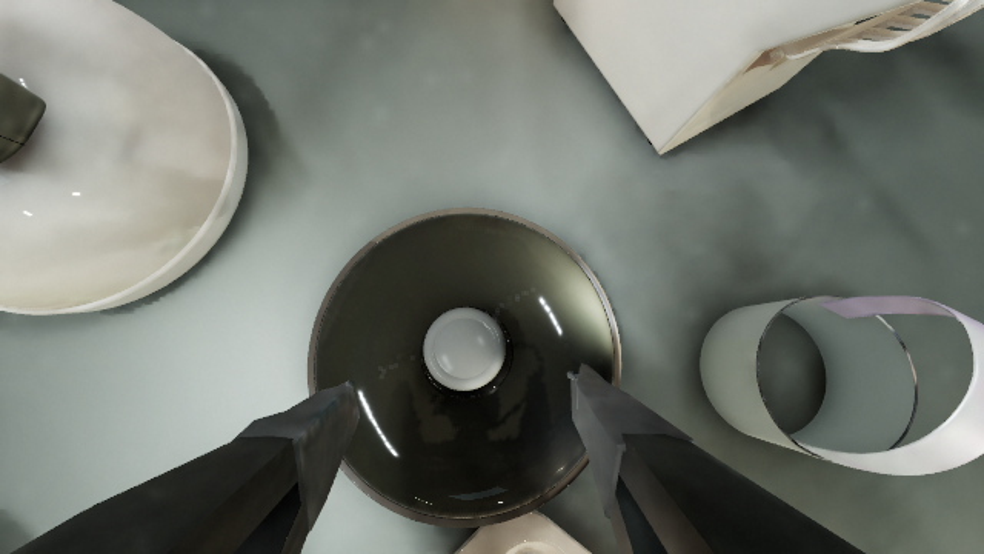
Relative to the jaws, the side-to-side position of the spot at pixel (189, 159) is 100 mm left.
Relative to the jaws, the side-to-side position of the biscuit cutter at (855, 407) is 147 mm right.
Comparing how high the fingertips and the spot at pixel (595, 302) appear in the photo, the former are lower.
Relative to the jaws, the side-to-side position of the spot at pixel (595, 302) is 49 mm right.
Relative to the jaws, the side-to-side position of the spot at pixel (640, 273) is 74 mm right.
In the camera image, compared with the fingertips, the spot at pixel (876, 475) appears lower.
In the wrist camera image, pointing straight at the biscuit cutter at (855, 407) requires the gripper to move down.
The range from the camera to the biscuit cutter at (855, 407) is 146 mm.
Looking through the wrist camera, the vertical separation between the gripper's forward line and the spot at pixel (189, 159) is 48 mm up.
